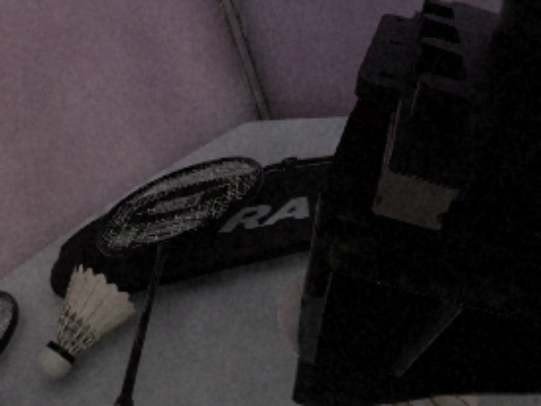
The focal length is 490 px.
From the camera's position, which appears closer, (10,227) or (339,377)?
(339,377)

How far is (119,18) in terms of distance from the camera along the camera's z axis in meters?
0.72

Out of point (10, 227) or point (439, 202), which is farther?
point (10, 227)

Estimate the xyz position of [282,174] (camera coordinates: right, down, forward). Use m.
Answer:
(0.013, -0.032, 0.545)

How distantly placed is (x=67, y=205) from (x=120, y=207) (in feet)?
0.44

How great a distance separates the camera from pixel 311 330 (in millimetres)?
89

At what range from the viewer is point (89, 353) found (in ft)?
1.20

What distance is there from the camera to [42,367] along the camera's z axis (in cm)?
33.4

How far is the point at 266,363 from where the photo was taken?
0.945 feet

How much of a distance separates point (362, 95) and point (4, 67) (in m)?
0.68

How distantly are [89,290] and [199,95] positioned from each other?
0.54 meters

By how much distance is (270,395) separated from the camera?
0.860ft

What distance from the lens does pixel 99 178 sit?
0.72 metres

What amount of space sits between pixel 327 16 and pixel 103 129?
0.38 m

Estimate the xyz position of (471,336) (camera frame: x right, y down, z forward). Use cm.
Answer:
(4.2, 2.7, 9.2)

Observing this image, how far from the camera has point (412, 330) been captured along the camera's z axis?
9.4cm

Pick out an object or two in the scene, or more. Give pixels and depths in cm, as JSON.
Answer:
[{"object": "white shuttlecock", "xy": [93, 306], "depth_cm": 35.5}]

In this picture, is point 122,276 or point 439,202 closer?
point 439,202
